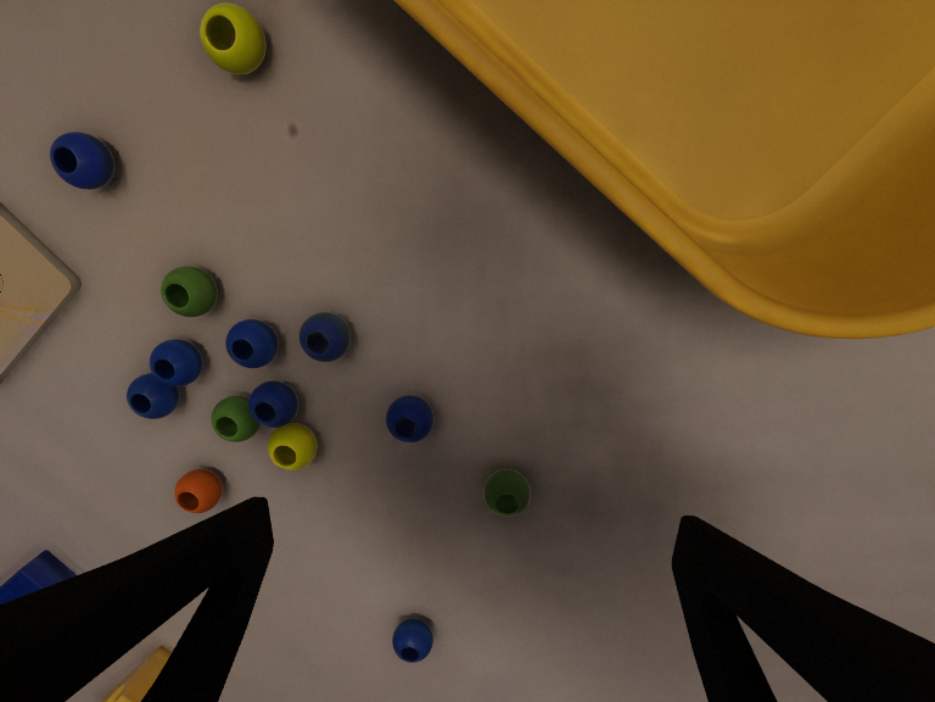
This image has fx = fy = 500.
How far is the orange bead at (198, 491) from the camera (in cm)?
20.5
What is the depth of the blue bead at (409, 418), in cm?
18.8
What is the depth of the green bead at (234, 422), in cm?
19.6
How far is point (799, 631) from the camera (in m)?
0.07
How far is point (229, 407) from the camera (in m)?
0.20
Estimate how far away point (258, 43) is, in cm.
15.7
